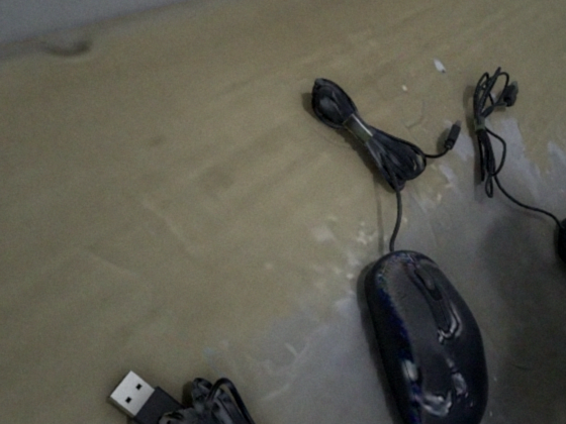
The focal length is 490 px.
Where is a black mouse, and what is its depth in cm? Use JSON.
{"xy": [444, 330], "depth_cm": 25.8}
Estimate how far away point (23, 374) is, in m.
0.177
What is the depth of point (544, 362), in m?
0.345
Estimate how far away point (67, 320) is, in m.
0.191
